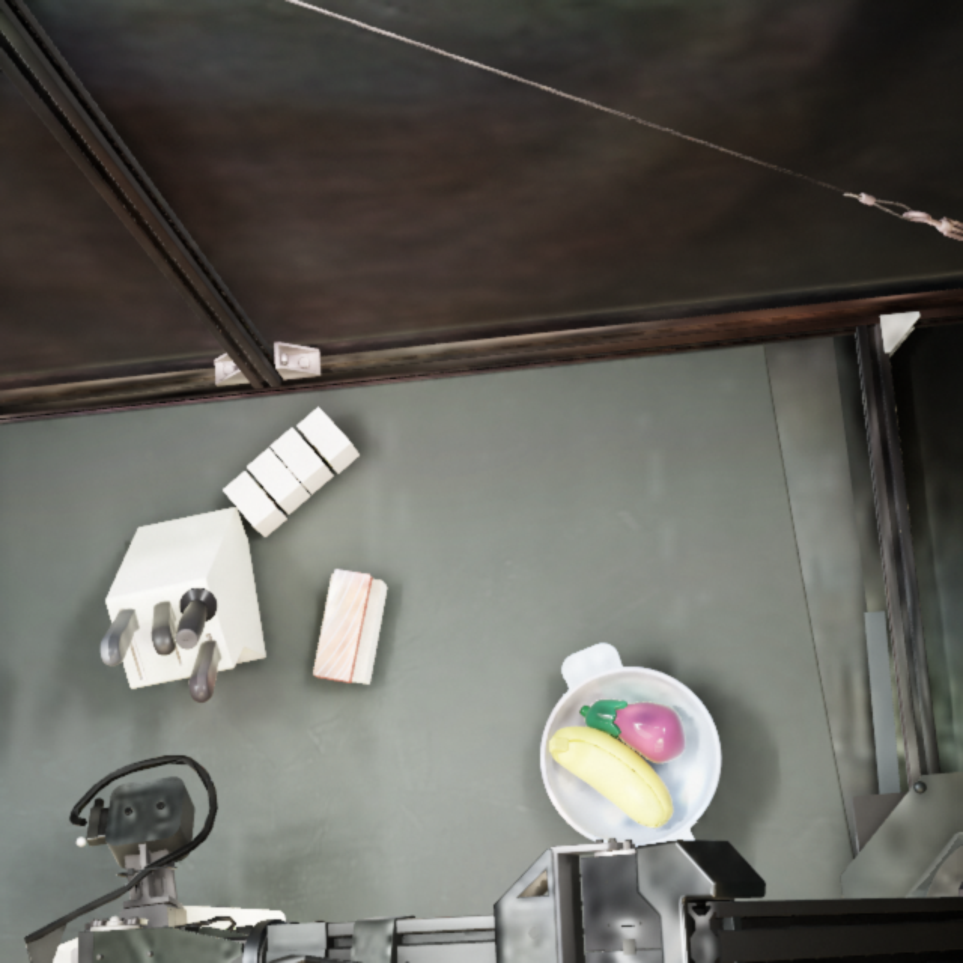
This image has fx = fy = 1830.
- width of the toy salmon slice at pixel (x=342, y=595) in scene: 0.03m.
- physical length of the toy salmon slice at pixel (x=342, y=595): 0.08m.
